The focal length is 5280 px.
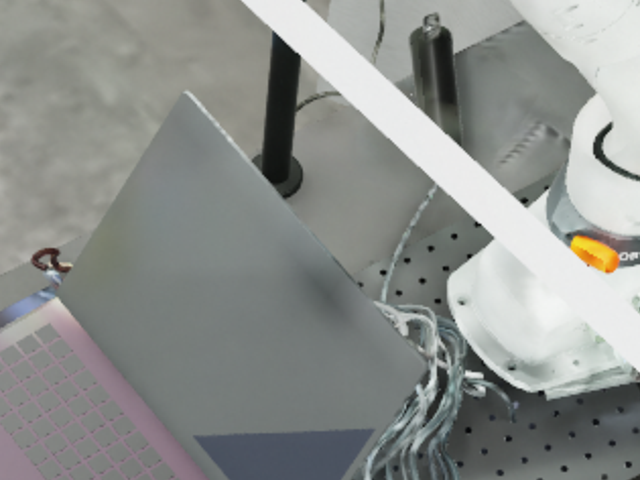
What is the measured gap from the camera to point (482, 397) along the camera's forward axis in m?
4.664

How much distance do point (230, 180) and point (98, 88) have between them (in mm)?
1486

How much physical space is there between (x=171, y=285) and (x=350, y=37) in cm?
131.5

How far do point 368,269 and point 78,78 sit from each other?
1226mm

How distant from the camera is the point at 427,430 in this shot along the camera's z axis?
4.600 metres

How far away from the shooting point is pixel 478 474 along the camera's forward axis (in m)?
4.619

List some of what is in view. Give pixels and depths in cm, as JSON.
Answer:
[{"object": "laptop", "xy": [43, 428], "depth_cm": 449.0}]

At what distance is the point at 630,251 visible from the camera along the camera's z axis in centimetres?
455.8

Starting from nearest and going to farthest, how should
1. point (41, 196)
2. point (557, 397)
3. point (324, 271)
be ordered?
point (324, 271) → point (557, 397) → point (41, 196)

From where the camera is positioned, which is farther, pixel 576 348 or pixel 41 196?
pixel 41 196

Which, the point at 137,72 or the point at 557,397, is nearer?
the point at 557,397

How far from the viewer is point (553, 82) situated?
487.7 cm

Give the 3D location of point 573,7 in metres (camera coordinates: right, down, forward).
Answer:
(0.201, -0.184, 4.186)

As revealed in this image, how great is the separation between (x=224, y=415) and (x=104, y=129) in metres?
1.450

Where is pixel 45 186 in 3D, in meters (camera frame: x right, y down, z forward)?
(-0.302, -0.059, 5.823)

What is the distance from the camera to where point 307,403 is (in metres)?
4.389

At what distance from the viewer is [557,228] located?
4.565m

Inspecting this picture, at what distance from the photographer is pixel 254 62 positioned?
592.1 centimetres
